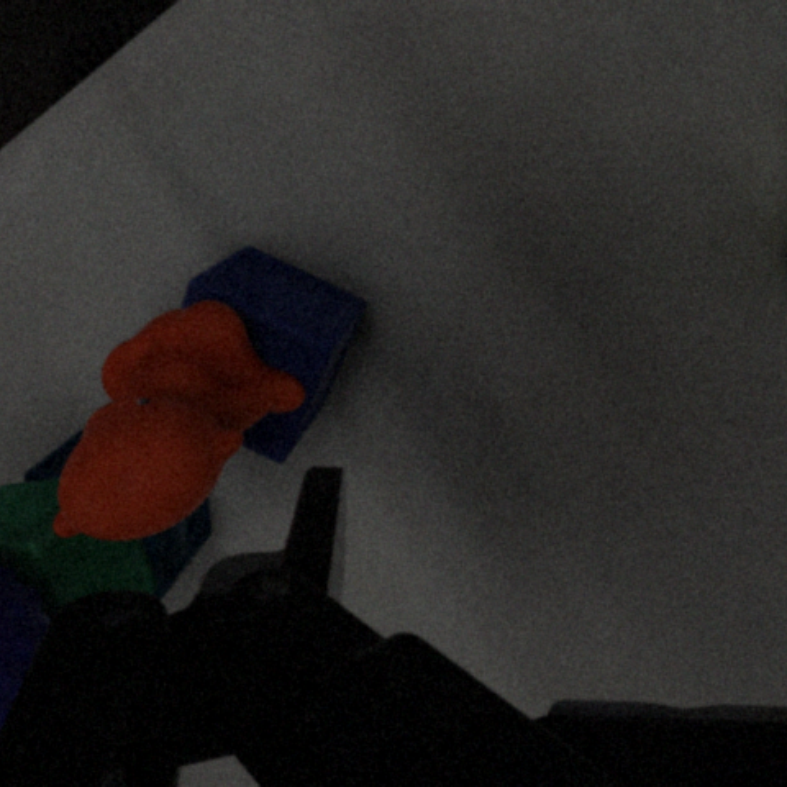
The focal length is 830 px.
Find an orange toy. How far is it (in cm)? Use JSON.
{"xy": [166, 427], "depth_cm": 23.4}
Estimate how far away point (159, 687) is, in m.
0.102
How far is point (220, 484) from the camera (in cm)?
38.0
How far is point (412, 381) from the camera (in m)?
0.341
